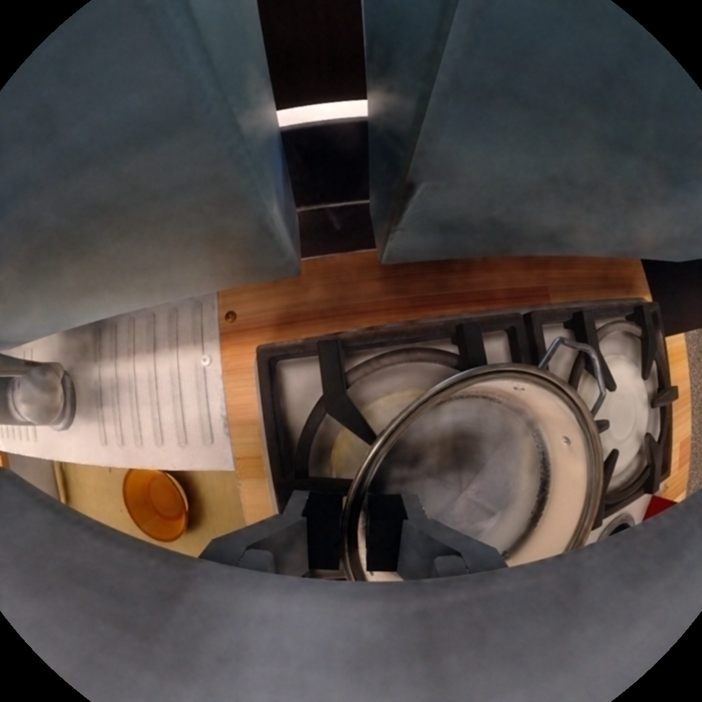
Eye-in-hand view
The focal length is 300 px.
What's the distance from my viewpoint to the orange bowl at (164, 502)? Use cm.
23.4 cm
Measure how far the surface at (547, 378) and the orange bowl at (164, 502) are from each other. Use cm.
32.5 cm
Can you estimate how far the faucet lever at (29, 390) is from the surface at (360, 333)? Use cm.
19.3 cm
